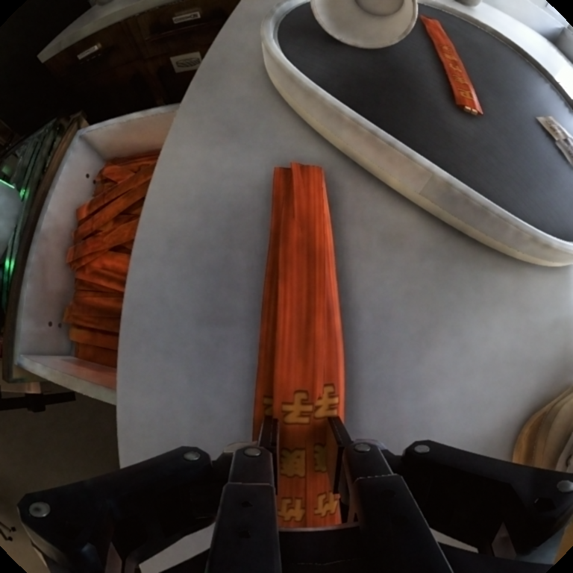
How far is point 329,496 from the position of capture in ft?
0.307

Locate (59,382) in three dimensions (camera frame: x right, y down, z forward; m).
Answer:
(-0.242, 0.102, 0.198)

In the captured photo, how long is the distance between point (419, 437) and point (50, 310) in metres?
0.433

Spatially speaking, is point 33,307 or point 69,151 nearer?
point 33,307

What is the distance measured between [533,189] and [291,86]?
19.4 centimetres

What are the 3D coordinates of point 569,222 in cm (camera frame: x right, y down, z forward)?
(22.9, -5.2, 12.2)

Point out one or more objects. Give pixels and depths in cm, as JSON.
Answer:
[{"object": "dark cabinet drawer", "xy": [95, 61], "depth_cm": 46.1}, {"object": "orange stick packet", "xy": [107, 236], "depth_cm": 28.8}]

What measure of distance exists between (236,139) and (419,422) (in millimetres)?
214

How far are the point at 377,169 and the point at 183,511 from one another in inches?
7.46

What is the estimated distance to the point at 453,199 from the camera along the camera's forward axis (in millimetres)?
123

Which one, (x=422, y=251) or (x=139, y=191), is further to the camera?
(x=139, y=191)

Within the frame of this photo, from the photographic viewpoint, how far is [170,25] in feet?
1.334

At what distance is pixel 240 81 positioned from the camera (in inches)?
7.14

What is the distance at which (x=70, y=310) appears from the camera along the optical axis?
285mm

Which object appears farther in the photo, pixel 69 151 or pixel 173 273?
pixel 69 151

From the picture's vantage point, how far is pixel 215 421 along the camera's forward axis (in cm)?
12.8

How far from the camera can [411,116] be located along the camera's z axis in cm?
14.2

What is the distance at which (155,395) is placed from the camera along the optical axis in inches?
5.17
